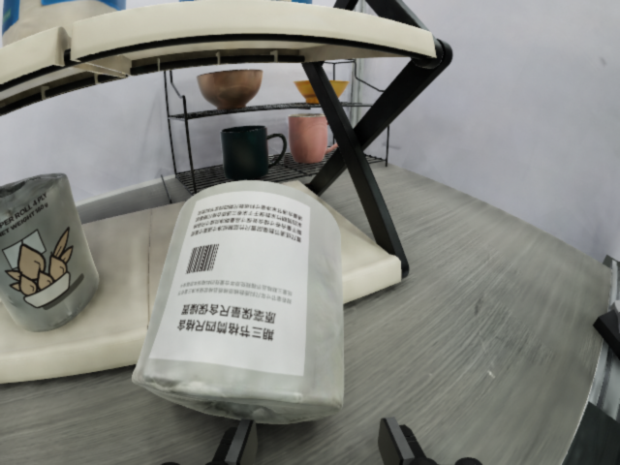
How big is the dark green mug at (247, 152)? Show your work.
Actual size ≈ 11.6 cm
Opposite edges: (222, 155), (286, 148)
Apparent size = √((286 - 222)² + (155 - 148)²) = 64 px
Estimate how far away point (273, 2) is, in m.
0.119
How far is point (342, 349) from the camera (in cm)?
13.5
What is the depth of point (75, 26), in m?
0.080
